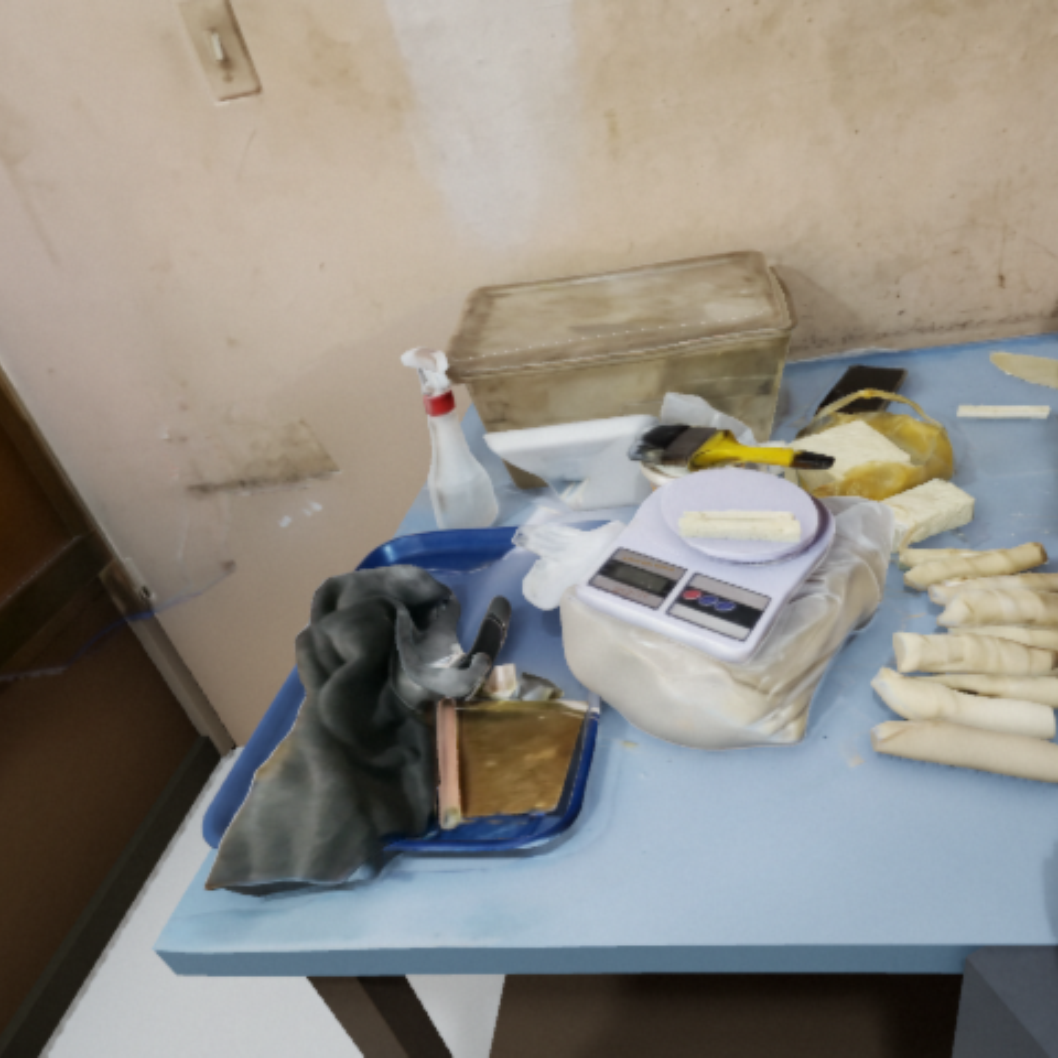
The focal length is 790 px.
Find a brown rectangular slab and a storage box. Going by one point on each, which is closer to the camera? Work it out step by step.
Brown rectangular slab: at (492, 763), depth ≈ 62.4 cm
Storage box: at (713, 294), depth ≈ 97.7 cm
Compare the depths: 62.4 < 97.7
Closer: brown rectangular slab
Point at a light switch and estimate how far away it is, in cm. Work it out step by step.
Position in the image: (210, 38)
Opposite edges: (192, 56), (243, 37)
Size in the image = √((243 - 192)² + (56 - 37)²) = 54 px
True size ≈ 7.4 cm
Depth = focal length × true size / size in the image = 790 × 7.4 / 54 = 108.3 cm
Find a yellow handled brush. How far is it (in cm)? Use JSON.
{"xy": [695, 450], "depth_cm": 79.6}
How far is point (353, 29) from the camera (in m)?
1.010
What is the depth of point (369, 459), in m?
1.367
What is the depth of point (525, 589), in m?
0.690
